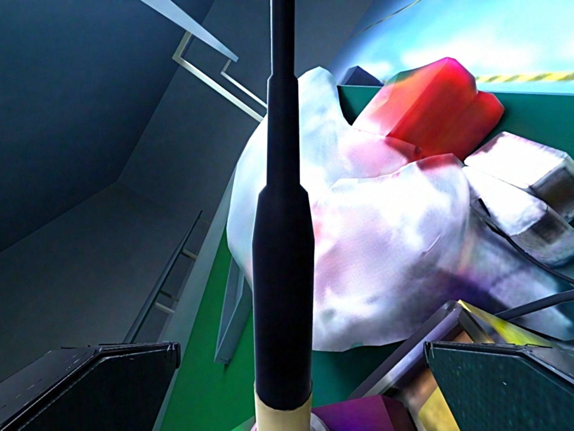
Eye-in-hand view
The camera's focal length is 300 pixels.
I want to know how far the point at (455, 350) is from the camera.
59 millimetres.
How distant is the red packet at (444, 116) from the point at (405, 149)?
65 millimetres.
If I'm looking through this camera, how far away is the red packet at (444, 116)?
317 millimetres.
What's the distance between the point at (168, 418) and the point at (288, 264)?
865 millimetres.
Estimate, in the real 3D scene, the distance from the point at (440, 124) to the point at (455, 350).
316 millimetres.
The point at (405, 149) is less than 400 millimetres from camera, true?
Yes.
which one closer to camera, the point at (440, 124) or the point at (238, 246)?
The point at (440, 124).
